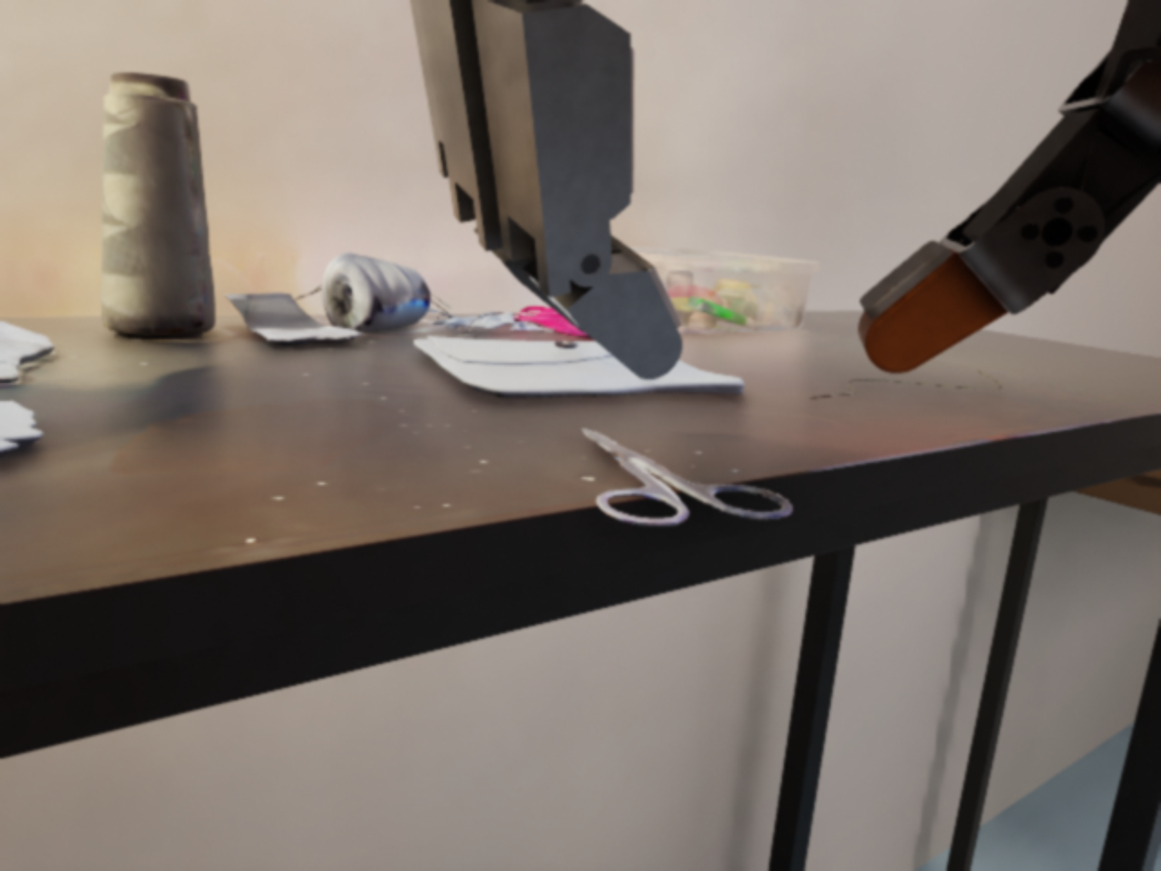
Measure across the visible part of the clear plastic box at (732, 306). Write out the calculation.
True size ≈ 4.3 cm
Edge pixels: (732, 332), (734, 272)
Size in the image = sqrt((734 - 732)^2 + (332 - 272)^2) = 60 px
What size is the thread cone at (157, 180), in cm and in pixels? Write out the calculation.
True size ≈ 12.4 cm
Edge pixels: (157, 74), (157, 339)
Size in the image = 339 - 74 = 265 px
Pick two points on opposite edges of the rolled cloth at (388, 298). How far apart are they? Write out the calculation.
True size ≈ 4.1 cm
Edge pixels: (382, 330), (396, 263)
Size in the image = sqrt((396 - 382)^2 + (330 - 263)^2) = 68 px
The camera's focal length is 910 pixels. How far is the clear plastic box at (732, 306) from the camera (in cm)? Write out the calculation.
Depth = focal length * true size / size in the image = 910 * 4.3 / 60 = 65.2 cm
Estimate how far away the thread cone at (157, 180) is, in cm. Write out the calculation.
Depth = focal length * true size / size in the image = 910 * 12.4 / 265 = 42.6 cm
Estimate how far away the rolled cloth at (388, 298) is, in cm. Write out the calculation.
Depth = focal length * true size / size in the image = 910 * 4.1 / 68 = 54.9 cm
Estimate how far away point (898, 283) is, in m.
0.223
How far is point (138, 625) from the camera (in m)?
0.187
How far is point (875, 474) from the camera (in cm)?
33.1
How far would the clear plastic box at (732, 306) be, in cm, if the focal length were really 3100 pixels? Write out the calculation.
Depth = focal length * true size / size in the image = 3100 * 4.3 / 60 = 222.2 cm
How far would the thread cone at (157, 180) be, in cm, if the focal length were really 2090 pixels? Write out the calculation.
Depth = focal length * true size / size in the image = 2090 * 12.4 / 265 = 97.8 cm
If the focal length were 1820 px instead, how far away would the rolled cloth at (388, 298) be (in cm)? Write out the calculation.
Depth = focal length * true size / size in the image = 1820 * 4.1 / 68 = 109.7 cm
